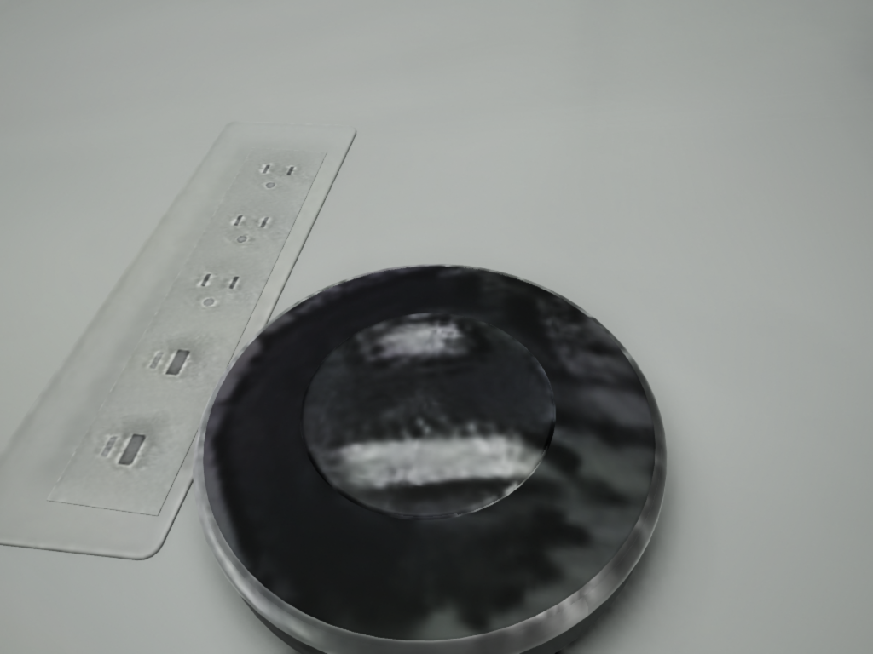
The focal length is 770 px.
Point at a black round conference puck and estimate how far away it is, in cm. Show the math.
Pixel: (414, 463)
Edges: (193, 458), (666, 458)
Size in the image = 666 - 193 = 473 px
Physical size ≈ 13.2 cm
Distance = focal length × physical size / size in the image = 770 × 13.2 / 473 = 21.5 cm
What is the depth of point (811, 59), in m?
0.412
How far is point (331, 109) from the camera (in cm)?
39.8
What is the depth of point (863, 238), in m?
0.312
